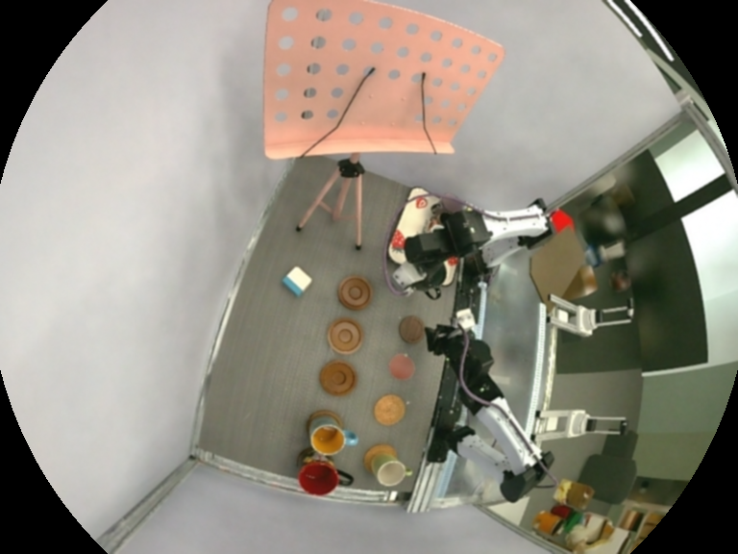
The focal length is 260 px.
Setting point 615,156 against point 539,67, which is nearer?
point 539,67

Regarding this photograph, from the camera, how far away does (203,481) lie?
492 mm

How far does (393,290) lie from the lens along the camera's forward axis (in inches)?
20.89

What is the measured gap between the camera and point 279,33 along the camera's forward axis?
0.213 meters

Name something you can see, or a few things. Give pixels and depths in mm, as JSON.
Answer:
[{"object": "blue cup", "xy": [322, 440], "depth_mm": 640}, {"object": "pink stand", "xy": [392, 112], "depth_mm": 405}, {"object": "light tan coaster", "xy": [389, 408], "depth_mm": 730}, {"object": "light green cup", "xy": [385, 468], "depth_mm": 658}, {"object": "brown wood coaster", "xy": [356, 297], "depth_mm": 805}]

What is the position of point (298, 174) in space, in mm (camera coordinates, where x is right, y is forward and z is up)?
(-257, 881, 372)

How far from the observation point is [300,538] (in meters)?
0.402

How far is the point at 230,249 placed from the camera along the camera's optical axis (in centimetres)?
64.9

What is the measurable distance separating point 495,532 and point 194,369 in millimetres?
1047

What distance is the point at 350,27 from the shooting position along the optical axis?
0.234 m

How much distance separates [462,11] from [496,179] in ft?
2.089

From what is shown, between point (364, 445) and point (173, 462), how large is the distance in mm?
568

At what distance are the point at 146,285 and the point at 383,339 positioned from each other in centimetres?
65.3

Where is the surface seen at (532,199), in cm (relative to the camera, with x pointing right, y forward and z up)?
(67.7, 90.5, 32.0)

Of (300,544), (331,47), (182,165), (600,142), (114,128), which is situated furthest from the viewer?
(600,142)

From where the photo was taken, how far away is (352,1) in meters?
0.196

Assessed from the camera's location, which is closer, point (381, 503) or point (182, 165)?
point (182, 165)

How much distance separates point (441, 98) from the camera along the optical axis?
39.7 centimetres
